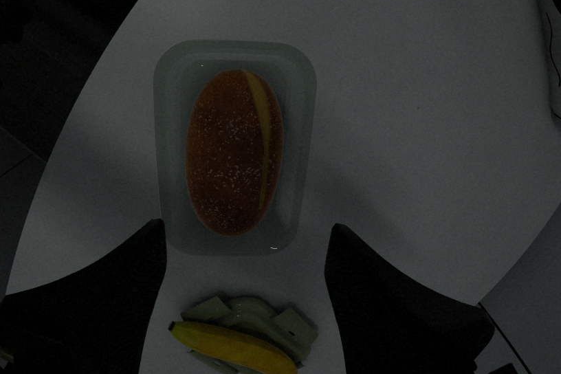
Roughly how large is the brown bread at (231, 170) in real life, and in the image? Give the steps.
True span: about 10.9 cm
Edge pixels: (226, 236), (240, 68)
Apparent span = sqrt((240 - 226)^2 + (236 - 68)^2) = 169 px
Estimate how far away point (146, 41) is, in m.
0.193
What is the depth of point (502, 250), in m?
0.303
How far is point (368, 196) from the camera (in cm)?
25.0
